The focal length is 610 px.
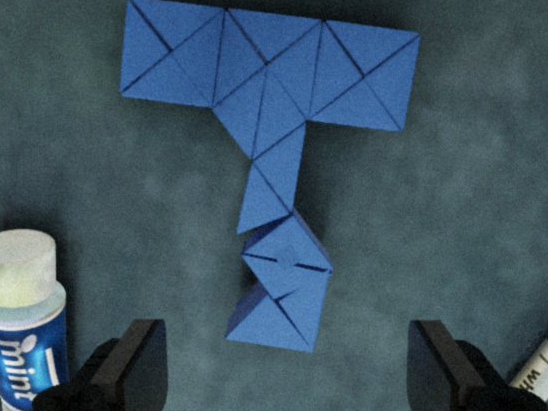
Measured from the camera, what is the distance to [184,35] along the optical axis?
8.10 inches

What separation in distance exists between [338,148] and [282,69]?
0.166ft

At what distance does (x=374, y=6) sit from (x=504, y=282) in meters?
0.132

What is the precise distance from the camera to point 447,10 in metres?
0.225

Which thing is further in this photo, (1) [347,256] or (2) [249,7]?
(1) [347,256]

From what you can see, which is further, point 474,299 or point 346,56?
point 474,299

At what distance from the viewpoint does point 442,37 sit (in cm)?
22.8

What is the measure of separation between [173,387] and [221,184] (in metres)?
0.110

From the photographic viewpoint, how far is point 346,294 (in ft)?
0.896

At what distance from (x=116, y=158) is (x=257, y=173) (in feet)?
0.228

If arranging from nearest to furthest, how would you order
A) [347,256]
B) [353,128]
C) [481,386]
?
[481,386], [353,128], [347,256]

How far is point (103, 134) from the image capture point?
24.5 centimetres

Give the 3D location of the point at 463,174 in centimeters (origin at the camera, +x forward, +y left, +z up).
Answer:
(25.0, -7.7, 1.3)

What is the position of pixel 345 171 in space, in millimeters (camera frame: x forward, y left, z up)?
(250, -29, 14)

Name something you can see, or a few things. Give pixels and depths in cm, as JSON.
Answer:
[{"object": "blue snake puzzle", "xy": [351, 92], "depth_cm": 20.9}]

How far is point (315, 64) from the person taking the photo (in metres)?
0.208

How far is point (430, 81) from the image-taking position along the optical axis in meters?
0.235

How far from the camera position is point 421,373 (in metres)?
0.136
